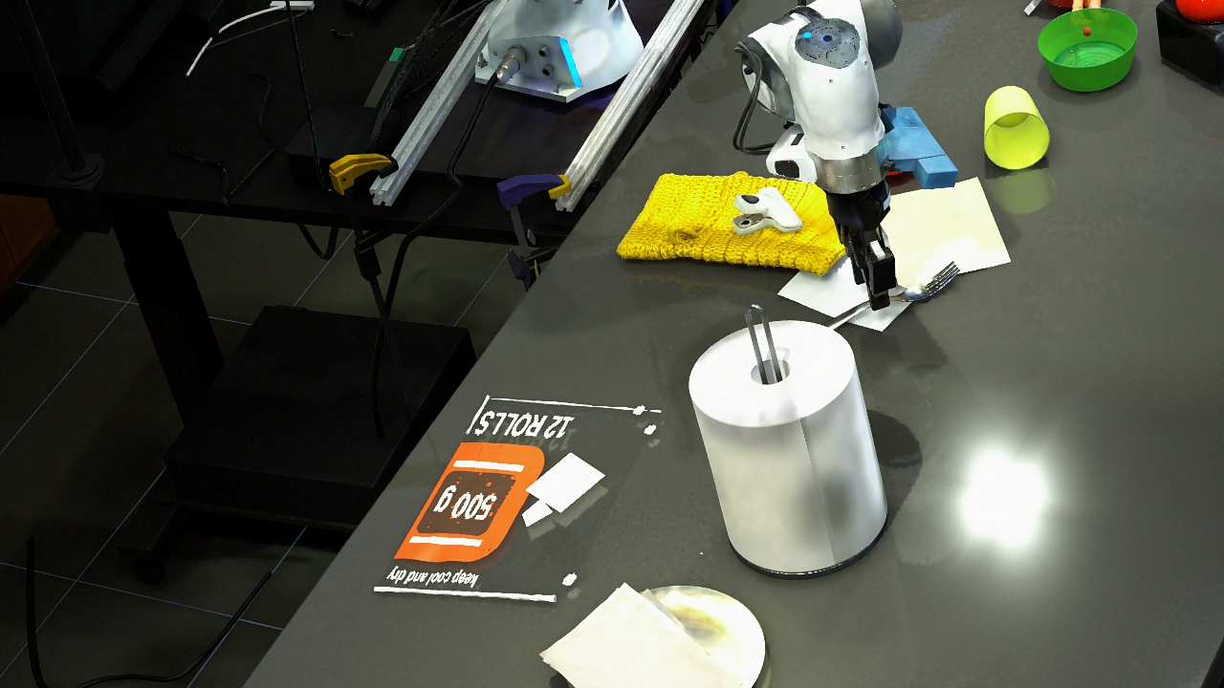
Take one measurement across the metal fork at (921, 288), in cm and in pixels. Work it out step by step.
Actual span ~ 7.2 cm
Opposite edges: (901, 300), (958, 269)
Apparent span = sqrt((958 - 901)**2 + (300 - 269)**2) = 65 px
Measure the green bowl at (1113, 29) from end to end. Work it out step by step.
Actual span ~ 11.9 cm
Opposite edges: (1038, 49), (1135, 49)
Apparent span = 1135 - 1038 = 97 px
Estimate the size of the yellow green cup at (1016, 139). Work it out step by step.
Actual span ~ 10.0 cm
Opposite edges: (1016, 87), (1016, 169)
Apparent span = 169 - 87 = 82 px
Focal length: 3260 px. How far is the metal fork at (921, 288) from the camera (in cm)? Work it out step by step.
Distance from the camera = focal length * actual span / apparent span = 3260 * 7.2 / 65 = 361.1 cm
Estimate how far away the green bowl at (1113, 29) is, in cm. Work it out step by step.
Distance from the camera = focal length * actual span / apparent span = 3260 * 11.9 / 97 = 399.9 cm
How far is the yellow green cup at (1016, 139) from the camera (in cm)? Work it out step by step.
Distance from the camera = focal length * actual span / apparent span = 3260 * 10.0 / 82 = 397.6 cm
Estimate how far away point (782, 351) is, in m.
3.318
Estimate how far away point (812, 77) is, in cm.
342.1
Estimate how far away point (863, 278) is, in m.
3.666
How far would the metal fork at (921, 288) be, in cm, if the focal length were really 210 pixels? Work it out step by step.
Distance from the camera = focal length * actual span / apparent span = 210 * 7.2 / 65 = 23.3 cm
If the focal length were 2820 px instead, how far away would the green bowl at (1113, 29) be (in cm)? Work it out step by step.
Distance from the camera = focal length * actual span / apparent span = 2820 * 11.9 / 97 = 346.0 cm
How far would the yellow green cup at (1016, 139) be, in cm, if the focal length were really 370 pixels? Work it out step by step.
Distance from the camera = focal length * actual span / apparent span = 370 * 10.0 / 82 = 45.1 cm
